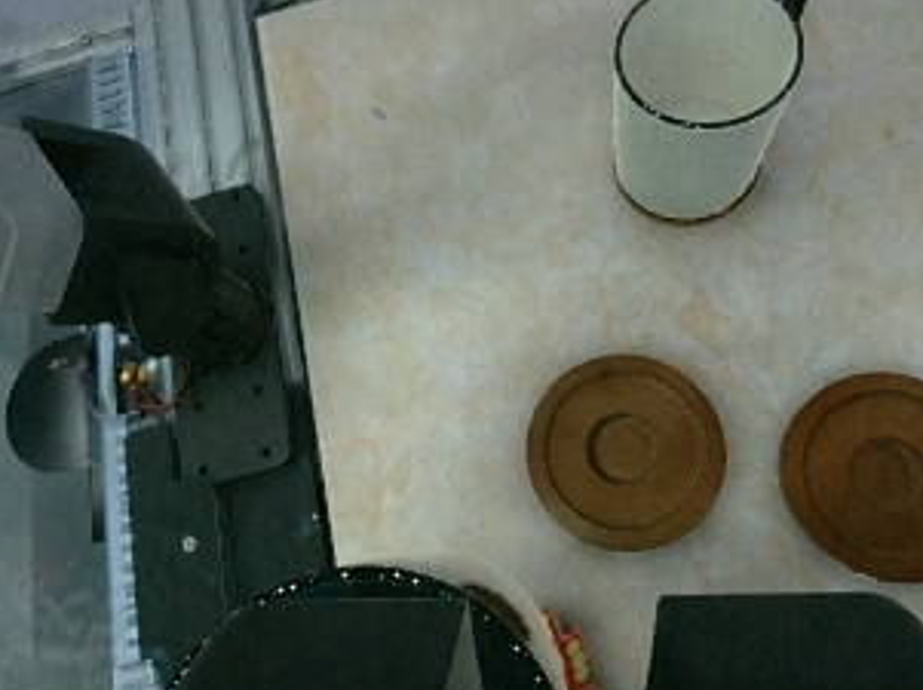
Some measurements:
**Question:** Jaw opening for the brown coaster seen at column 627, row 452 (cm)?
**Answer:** 11.0 cm

